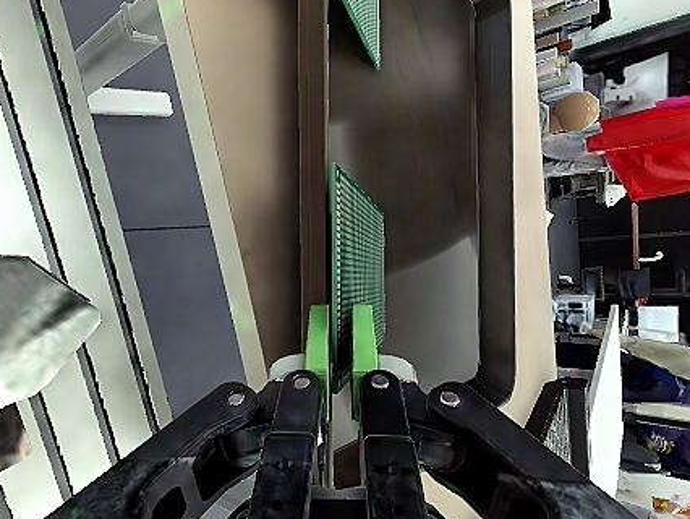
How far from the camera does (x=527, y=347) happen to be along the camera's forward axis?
555 millimetres

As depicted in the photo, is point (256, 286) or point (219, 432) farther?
point (256, 286)

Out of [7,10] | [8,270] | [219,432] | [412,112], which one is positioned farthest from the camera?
[412,112]

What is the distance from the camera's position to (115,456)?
260 mm

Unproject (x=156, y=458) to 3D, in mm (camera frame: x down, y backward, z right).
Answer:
(48, -95, -46)

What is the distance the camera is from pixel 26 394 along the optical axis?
17.9cm

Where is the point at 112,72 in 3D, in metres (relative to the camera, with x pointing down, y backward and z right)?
(-0.334, -0.737, -0.420)

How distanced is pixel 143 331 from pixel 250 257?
145 mm

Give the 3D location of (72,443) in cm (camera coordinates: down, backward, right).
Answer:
(11.1, -23.4, -16.4)

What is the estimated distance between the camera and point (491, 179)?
406mm

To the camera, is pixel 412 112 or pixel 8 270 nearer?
pixel 8 270

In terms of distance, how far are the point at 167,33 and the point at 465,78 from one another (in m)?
0.293

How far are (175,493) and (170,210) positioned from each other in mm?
1109

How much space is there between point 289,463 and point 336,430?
13.6 cm

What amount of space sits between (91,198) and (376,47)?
20.1 cm

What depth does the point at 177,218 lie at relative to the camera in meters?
1.122

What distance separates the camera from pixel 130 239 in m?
1.012

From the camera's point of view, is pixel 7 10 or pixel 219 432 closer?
pixel 219 432

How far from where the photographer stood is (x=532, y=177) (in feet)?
1.961

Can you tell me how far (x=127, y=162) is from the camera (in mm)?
1017

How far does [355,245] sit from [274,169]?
0.055 m

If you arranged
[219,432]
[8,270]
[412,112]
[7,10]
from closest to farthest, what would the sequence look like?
[219,432], [8,270], [7,10], [412,112]

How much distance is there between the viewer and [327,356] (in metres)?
0.133
